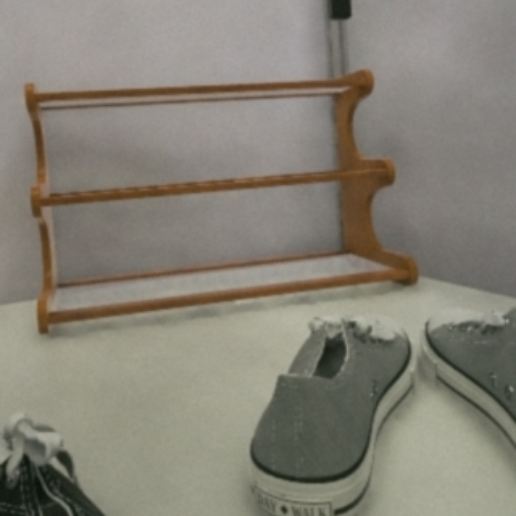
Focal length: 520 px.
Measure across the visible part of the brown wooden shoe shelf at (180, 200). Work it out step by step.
Real size ≈ 49.8 cm
Edges: (32, 209), (383, 190)
Apparent size = √((383 − 32)² + (209 − 190)²) = 352 px
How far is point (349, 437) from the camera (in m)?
0.279
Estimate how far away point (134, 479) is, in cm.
32.0
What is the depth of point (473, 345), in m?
0.375
